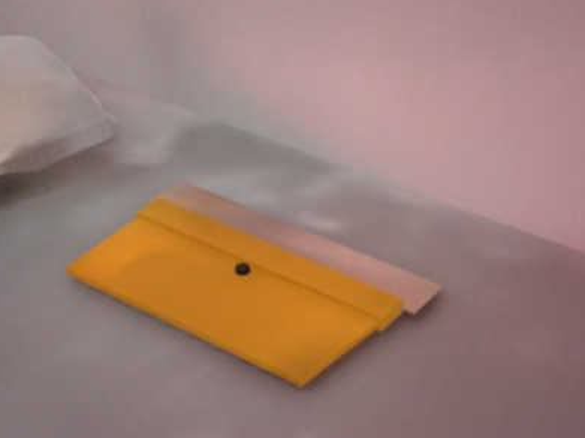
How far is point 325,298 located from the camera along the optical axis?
2.071ft

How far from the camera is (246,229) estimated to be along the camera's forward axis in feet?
2.277

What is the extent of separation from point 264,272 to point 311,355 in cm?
7.9

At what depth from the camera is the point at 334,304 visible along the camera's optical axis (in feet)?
2.056

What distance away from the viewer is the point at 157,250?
672 mm

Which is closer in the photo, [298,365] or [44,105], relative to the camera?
[298,365]

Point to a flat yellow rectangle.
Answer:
(292,290)

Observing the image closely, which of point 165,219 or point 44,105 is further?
point 44,105

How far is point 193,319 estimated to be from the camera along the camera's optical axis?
615 mm

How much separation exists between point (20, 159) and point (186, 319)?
0.181 meters

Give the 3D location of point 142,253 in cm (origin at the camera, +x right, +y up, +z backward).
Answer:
(-8.7, -2.0, -66.9)

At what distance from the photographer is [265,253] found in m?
0.665

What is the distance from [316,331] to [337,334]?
0.45 inches

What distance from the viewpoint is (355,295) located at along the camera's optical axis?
630mm

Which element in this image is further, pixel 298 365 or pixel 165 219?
pixel 165 219

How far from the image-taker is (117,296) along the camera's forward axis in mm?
638

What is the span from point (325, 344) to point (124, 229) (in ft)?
0.534

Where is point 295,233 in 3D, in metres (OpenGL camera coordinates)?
(0.002, -0.009, -0.690)
